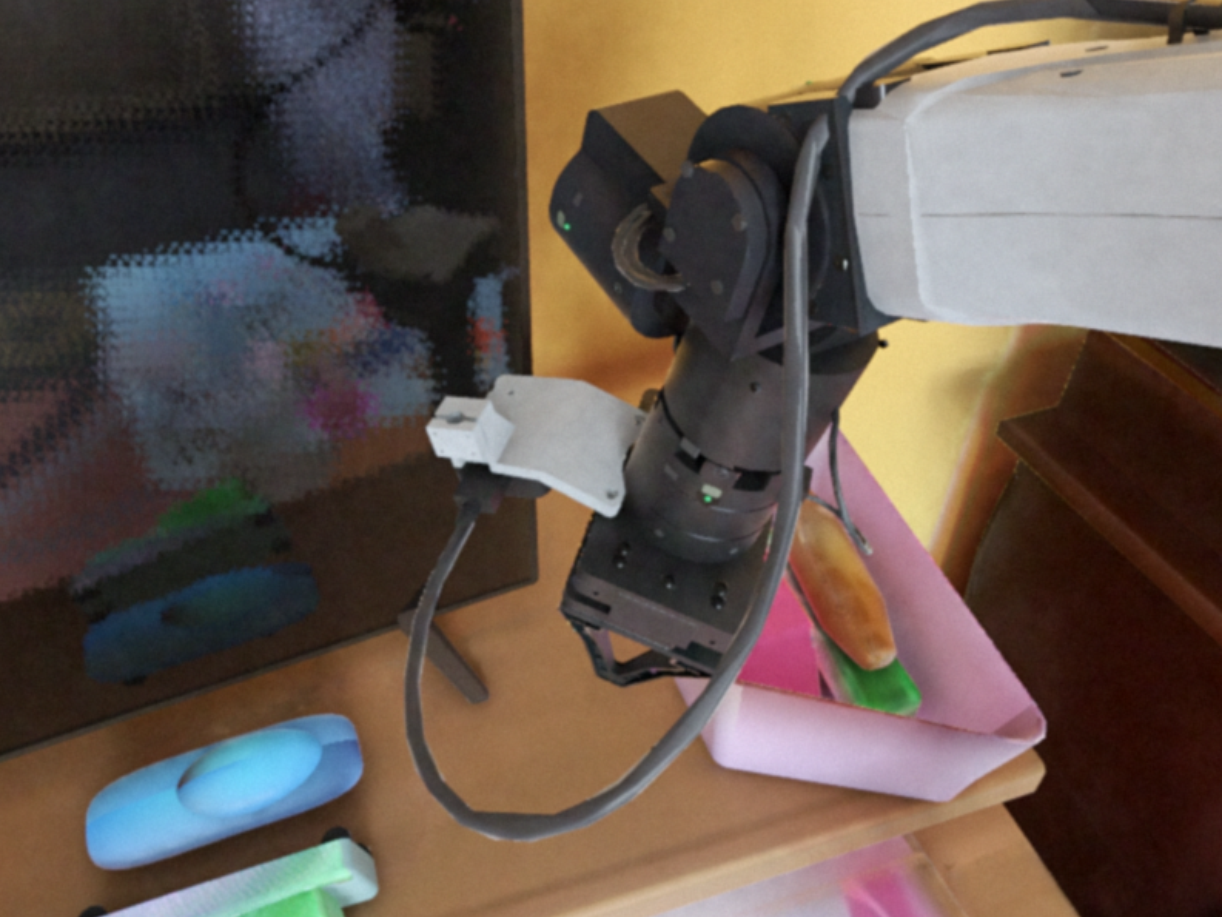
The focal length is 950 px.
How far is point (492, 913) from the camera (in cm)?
44.1
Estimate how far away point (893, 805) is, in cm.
48.1
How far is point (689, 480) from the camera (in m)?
0.324
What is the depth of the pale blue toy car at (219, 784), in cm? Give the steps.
Real size ≈ 4.7 cm
Edge pixels: (206, 746), (236, 833)
Size in the image = sqrt((236 - 206)^2 + (833 - 746)^2) = 92 px
Depth = focal length * real size / size in the image = 950 * 4.7 / 92 = 48.5 cm
